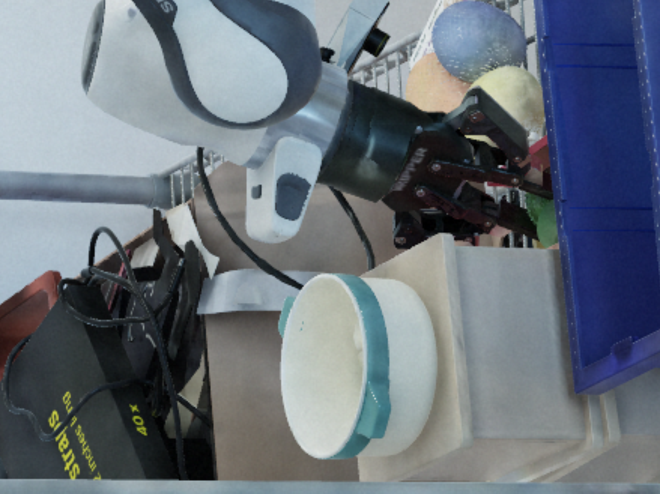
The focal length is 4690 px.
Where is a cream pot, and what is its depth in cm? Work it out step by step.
Location: (402, 403)
Edge pixels: (354, 274), (363, 456)
Size in pixels = sqrt((363 - 354)**2 + (456 - 274)**2) = 182 px
True size ~ 12.2 cm
Distance from the camera = focal length * true size / size in pixels = 4690 * 12.2 / 182 = 314.4 cm
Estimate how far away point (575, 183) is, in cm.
321.7
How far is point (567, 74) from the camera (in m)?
3.24
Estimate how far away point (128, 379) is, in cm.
354.6
